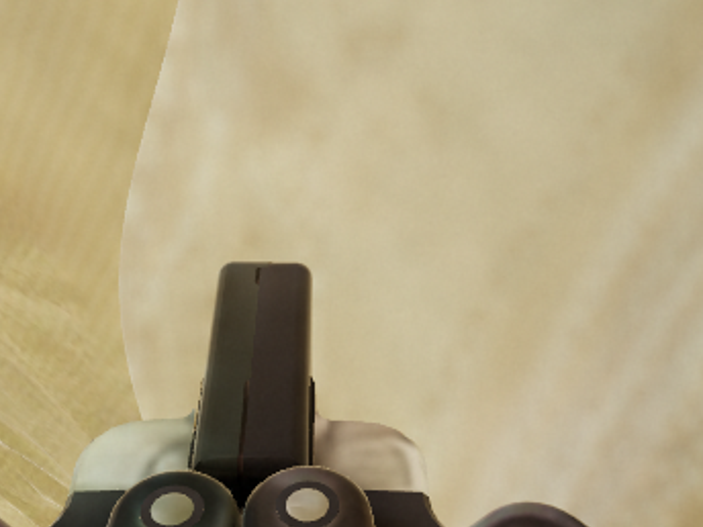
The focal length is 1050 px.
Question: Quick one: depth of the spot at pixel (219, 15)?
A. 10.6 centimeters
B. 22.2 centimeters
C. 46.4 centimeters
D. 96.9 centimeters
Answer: B

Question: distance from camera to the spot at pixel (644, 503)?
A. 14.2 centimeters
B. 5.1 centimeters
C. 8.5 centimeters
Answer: A

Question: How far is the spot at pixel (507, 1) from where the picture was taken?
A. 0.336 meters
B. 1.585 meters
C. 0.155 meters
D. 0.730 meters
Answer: C

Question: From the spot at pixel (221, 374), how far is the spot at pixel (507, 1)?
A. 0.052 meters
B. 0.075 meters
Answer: B

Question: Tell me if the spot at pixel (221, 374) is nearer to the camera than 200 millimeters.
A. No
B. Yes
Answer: B

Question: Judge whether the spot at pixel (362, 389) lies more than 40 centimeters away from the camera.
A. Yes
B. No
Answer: B

